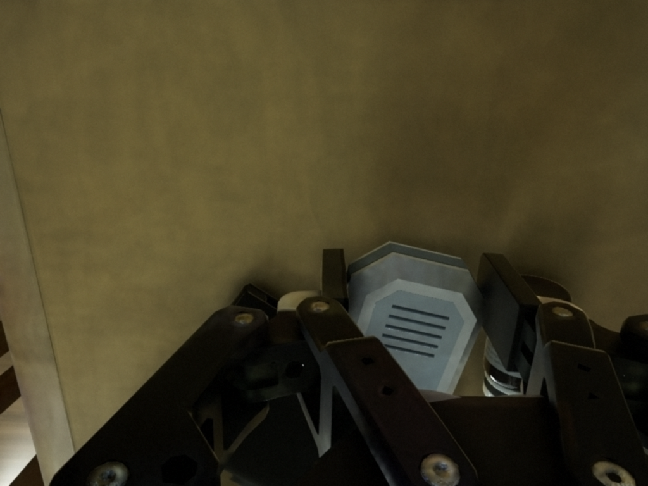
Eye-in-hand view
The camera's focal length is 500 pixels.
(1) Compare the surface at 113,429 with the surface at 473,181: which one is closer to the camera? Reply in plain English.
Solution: The nearer one is the surface at 113,429.
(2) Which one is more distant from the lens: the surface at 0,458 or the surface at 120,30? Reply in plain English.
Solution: The surface at 0,458, I'd say.
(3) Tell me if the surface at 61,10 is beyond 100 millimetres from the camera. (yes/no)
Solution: yes
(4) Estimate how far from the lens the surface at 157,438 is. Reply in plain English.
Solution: Depth: 80 millimetres.
